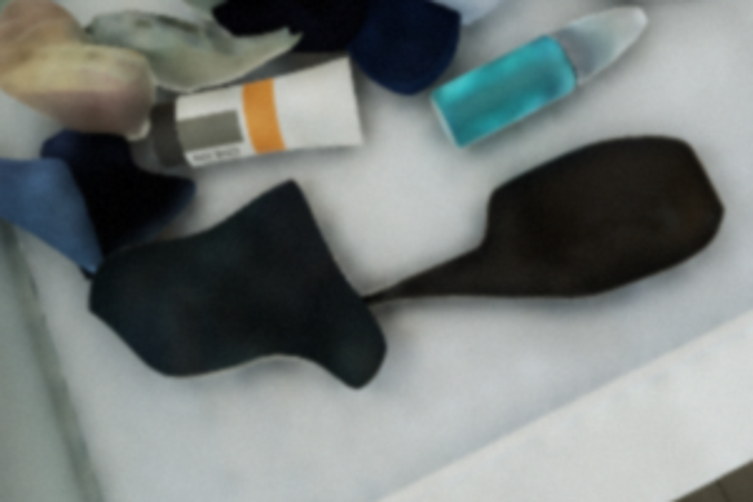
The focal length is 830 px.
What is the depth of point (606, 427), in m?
0.14
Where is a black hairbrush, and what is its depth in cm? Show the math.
Position in the image: (641, 204)
Opposite edges: (514, 176), (559, 298)
Apparent size = √((559 - 514)² + (298 - 176)²) = 130 px
Physical size ≈ 5.0 cm
Depth = focal length · physical size / apparent size = 830 · 5.0 / 130 = 31.9 cm
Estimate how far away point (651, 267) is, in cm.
30.2
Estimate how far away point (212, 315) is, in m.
0.31
